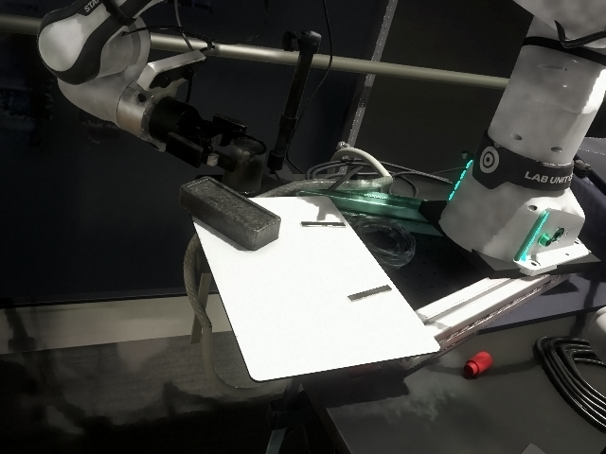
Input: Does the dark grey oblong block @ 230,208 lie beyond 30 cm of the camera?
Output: yes
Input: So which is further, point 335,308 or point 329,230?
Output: point 329,230
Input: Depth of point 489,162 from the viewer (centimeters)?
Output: 70.7 cm
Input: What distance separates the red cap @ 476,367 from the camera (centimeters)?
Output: 61.7 cm
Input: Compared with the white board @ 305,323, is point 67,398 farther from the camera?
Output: yes
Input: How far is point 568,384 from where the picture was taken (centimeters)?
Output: 62.8 cm
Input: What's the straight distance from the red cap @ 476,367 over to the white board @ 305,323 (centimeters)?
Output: 20.7 cm
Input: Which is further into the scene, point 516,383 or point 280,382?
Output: point 280,382
